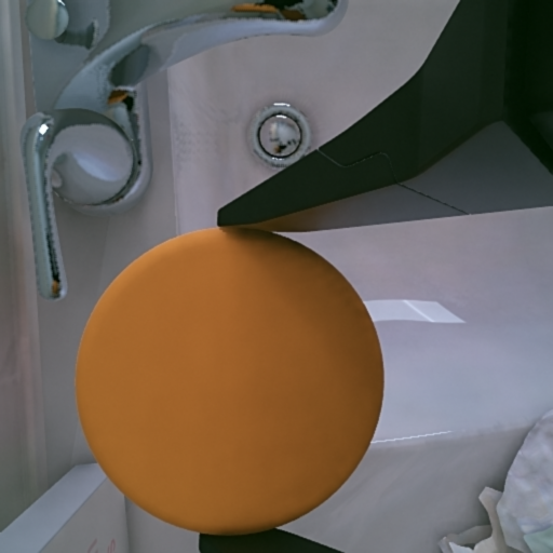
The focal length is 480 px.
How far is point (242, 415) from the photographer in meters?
0.111

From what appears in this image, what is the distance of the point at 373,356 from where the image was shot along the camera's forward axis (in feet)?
0.371

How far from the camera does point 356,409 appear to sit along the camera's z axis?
0.370 ft

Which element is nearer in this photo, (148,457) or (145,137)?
(148,457)

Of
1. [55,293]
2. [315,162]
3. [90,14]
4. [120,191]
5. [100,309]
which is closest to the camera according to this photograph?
[315,162]

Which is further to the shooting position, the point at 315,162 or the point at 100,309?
the point at 100,309

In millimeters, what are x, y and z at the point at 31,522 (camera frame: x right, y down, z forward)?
(-95, 96, 189)

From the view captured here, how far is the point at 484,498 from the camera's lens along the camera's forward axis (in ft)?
0.813

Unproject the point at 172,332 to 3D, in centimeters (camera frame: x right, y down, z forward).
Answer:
(-2.4, 1.3, 11.1)

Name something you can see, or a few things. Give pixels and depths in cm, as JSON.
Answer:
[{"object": "tap lever", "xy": [59, 148], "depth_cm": 17.4}, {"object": "drain lift rod", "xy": [52, 13], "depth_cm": 19.5}, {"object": "basin stopper", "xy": [279, 127], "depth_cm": 38.5}]

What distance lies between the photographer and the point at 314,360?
0.368 feet

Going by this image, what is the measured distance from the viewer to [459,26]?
0.199 feet

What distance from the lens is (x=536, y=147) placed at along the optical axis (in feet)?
0.215

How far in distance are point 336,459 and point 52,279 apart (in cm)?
11.1

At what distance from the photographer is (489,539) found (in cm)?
24.1

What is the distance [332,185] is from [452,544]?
0.762 feet

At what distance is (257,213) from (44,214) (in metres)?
0.097

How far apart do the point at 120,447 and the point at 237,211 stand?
2.35 inches
